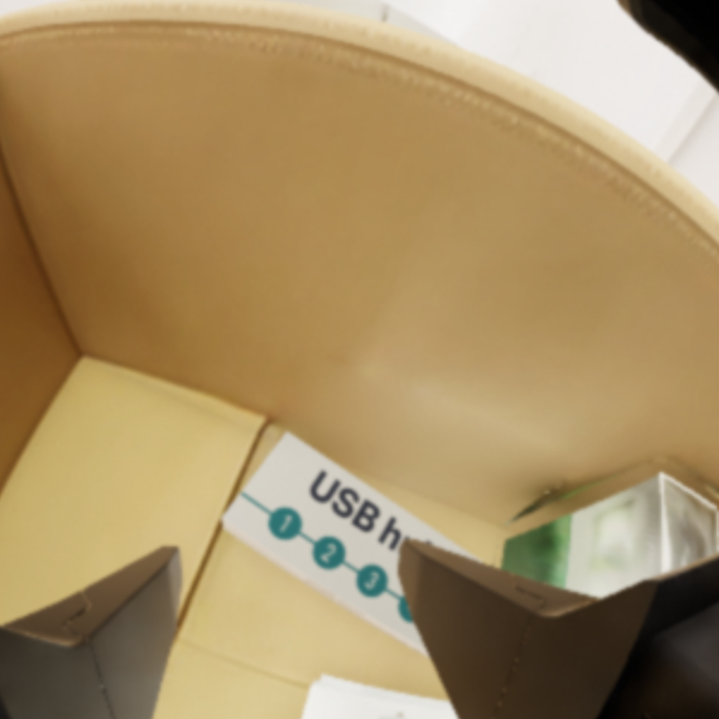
### depth from camera for the point at (154, 176)
Answer in a sentence.
It's roughly 155 mm from the lens.

### Is the point at (224, 363) less than 360 mm from the camera? Yes or no?
Yes.

### What's the 3D distance the point at (636, 425) to the point at (154, 176)? Tell me briefly.
Close to 247 mm.

